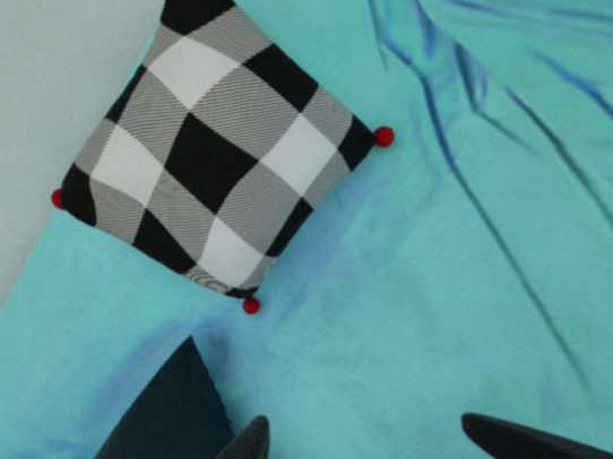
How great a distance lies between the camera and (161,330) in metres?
0.650

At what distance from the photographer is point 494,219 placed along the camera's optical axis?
0.440m

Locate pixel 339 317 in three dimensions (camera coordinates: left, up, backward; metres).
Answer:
(-0.050, -0.141, -0.513)

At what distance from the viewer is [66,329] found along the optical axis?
1.916 feet

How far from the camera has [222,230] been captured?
1.385 ft

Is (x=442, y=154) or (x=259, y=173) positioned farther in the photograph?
(x=442, y=154)

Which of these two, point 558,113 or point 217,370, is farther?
point 217,370

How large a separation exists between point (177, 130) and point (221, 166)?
0.067m

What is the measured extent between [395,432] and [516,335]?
0.199 m

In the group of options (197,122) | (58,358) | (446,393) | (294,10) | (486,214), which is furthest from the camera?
(58,358)

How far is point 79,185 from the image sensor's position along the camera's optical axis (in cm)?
39.9

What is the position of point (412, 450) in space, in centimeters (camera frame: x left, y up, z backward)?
(-13.4, -28.8, -41.7)

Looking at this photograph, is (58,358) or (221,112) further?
(58,358)

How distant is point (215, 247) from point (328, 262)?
201mm

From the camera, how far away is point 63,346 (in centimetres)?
58.8

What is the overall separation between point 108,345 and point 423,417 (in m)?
0.589

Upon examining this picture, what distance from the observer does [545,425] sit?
36.3 centimetres

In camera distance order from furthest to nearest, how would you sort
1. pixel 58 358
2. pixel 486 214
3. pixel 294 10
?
pixel 58 358 > pixel 294 10 > pixel 486 214

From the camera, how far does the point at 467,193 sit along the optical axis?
465 millimetres

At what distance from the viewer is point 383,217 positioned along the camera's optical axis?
518mm

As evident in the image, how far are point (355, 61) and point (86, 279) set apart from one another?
621 millimetres

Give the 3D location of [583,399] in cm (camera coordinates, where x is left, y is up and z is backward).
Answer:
(-28.6, -17.9, -35.4)

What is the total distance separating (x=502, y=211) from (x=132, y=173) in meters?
0.473
